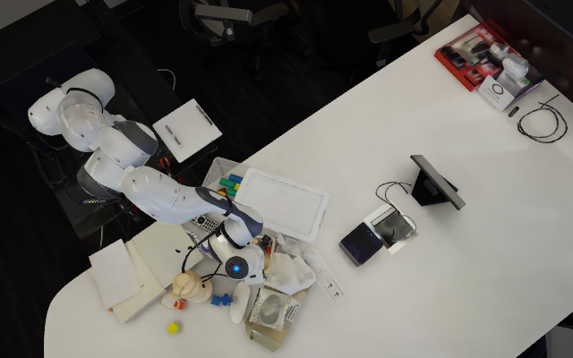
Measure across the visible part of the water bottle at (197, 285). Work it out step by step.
True size ≈ 9.9 cm
Edges: (194, 301), (200, 274)
Apparent size = √((200 − 194)² + (301 − 274)²) = 28 px
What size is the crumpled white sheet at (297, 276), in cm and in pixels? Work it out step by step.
True size ≈ 16.7 cm
Edges: (270, 266), (313, 283)
Apparent size = √((313 − 270)² + (283 − 266)²) = 46 px
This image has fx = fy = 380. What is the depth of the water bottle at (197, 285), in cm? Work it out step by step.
Depth = focal length × true size / apparent size = 380 × 9.9 / 28 = 134.4 cm
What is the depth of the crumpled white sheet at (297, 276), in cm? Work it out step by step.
Depth = focal length × true size / apparent size = 380 × 16.7 / 46 = 138.0 cm
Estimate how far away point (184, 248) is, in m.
1.445
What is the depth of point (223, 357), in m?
1.340
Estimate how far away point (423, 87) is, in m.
1.709
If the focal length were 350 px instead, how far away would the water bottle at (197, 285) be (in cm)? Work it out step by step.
Depth = focal length × true size / apparent size = 350 × 9.9 / 28 = 123.8 cm
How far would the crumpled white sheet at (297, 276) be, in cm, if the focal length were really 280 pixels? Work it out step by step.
Depth = focal length × true size / apparent size = 280 × 16.7 / 46 = 101.7 cm
